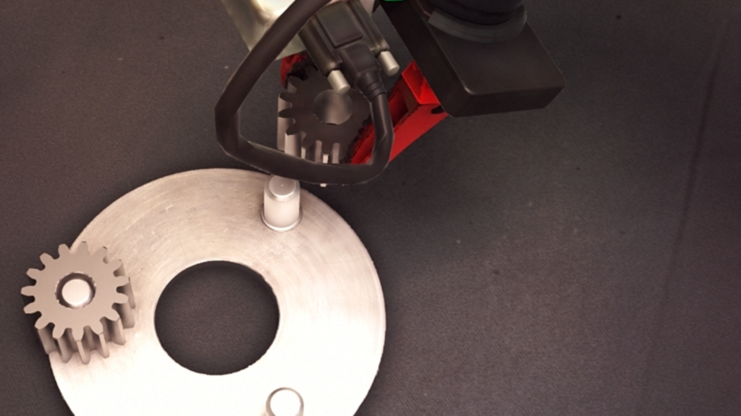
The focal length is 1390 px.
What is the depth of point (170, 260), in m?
0.572
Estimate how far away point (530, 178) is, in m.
0.606
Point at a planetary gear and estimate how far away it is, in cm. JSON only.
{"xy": [110, 304], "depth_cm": 53.3}
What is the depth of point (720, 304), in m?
0.581
